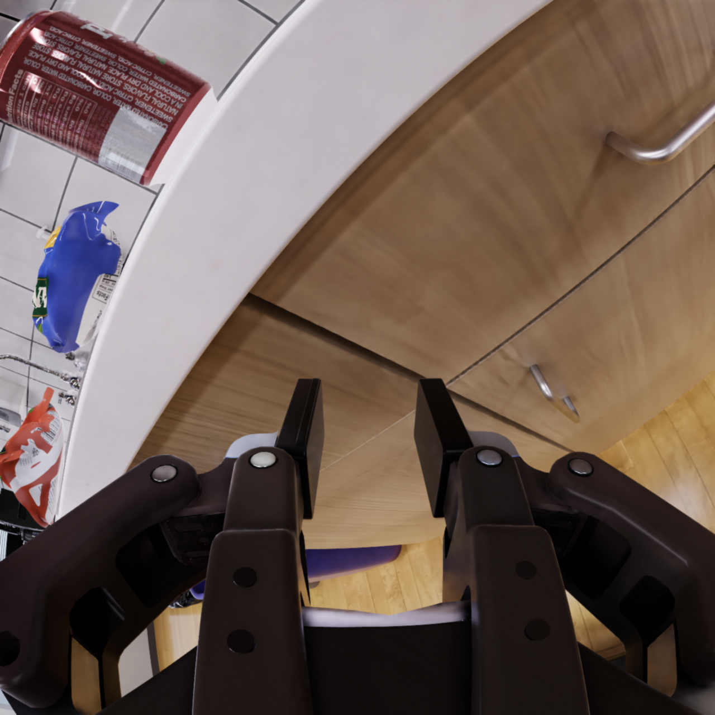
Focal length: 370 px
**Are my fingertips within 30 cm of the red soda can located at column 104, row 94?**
yes

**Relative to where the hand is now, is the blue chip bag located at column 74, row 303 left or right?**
left

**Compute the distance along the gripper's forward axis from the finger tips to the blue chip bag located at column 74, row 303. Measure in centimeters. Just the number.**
10.0

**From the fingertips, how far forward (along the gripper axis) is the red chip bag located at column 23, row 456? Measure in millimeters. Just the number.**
84

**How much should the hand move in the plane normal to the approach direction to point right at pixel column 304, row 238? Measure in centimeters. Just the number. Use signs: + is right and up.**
(-2.4, 4.9)

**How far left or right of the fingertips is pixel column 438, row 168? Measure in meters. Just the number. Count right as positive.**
0.026

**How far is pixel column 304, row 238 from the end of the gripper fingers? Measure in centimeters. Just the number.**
6.8

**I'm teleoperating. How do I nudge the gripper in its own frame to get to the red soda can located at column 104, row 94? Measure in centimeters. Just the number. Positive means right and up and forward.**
(-10.0, 11.6, 2.1)

